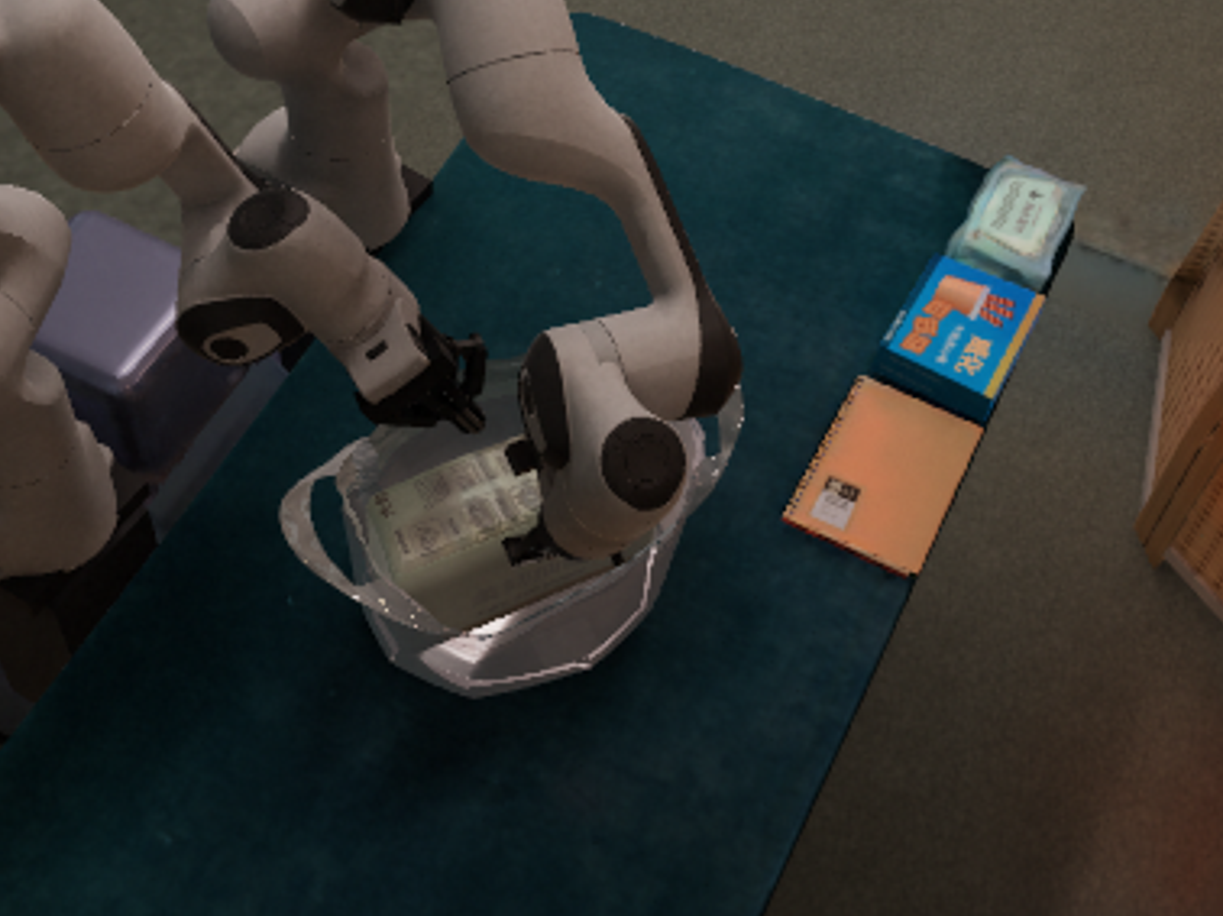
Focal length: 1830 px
Please work out how wide the tan spiral notebook is. -> 0.15 m
How far do you reckon the tan spiral notebook near 865,483 is from the blue box near 962,367? -> 0.18 m
Does the blue box fit in 0.34 m of space side to side? Answer yes or no. -> Yes
